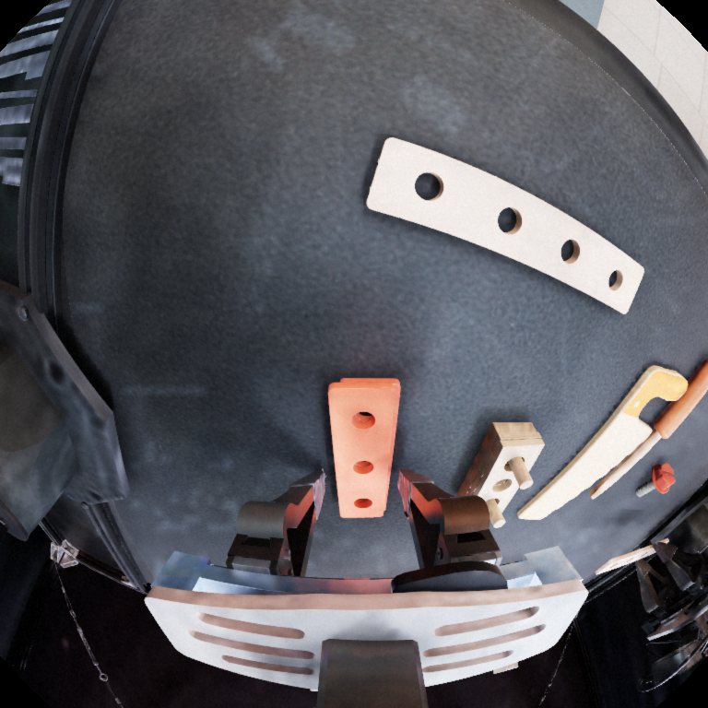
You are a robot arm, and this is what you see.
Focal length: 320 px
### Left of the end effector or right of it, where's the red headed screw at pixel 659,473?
right

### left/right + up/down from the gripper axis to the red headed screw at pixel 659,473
right by 30.2cm / down by 4.5cm

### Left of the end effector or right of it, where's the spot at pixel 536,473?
right

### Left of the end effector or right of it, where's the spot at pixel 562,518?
right

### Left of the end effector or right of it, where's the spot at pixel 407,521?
right

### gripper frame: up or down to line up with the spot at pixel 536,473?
down

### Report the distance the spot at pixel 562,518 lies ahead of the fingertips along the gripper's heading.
4.6cm

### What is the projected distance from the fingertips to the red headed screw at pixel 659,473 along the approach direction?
1.0cm

